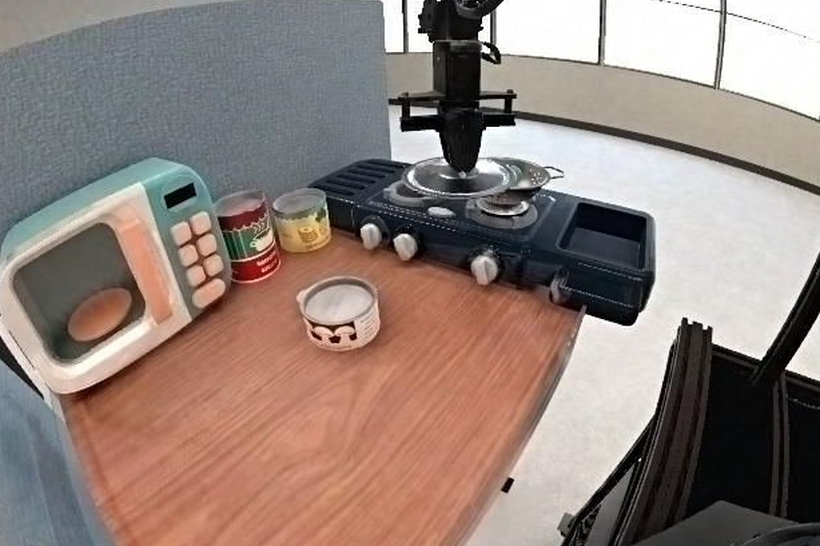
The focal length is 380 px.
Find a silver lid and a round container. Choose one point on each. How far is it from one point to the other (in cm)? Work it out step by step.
Silver lid: pixel (437, 178), depth ≈ 31.5 cm
Round container: pixel (329, 303), depth ≈ 31.6 cm
Offset across the image ≈ 14.2 cm
Depth offset = 31.6 - 31.5 = 0.1 cm
Total distance = sqrt(offset across the image^2 + depth offset^2) = sqrt(14.2^2 + 0.1^2) = 14.2 cm
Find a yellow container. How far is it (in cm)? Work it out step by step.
Pixel: (313, 230)
Edge pixels: (276, 225), (328, 217)
Size in the image = sqrt((328 - 276)^2 + (225 - 217)^2) = 53 px
Physical size ≈ 6.3 cm
Distance = focal length * physical size / size in the image = 380 * 6.3 / 53 = 45.2 cm
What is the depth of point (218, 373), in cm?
27.0
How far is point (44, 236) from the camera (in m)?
0.180
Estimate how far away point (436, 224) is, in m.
0.399
